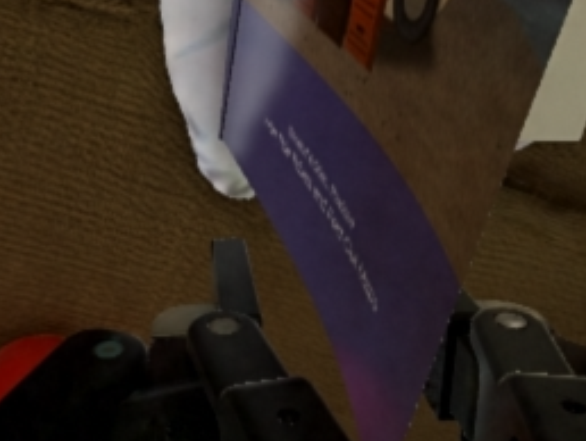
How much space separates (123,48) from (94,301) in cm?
10.6

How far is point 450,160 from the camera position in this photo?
0.433 feet

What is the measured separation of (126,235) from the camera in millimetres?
298

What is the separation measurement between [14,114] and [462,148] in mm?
190

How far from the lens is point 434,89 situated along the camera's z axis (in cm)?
13.9

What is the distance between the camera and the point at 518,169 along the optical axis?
0.36 metres

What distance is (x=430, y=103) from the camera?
14.1cm

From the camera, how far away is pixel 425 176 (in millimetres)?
141

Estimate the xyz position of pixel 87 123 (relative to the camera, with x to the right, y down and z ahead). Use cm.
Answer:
(-7.7, -3.6, 27.4)

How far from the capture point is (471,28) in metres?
0.13

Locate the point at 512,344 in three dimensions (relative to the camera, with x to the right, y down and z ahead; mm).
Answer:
(33, 19, 125)

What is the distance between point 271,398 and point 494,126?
0.173 feet

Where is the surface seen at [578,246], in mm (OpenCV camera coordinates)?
(127, 10, 368)

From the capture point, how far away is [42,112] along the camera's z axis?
0.878 feet

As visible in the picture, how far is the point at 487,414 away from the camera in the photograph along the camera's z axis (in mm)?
122
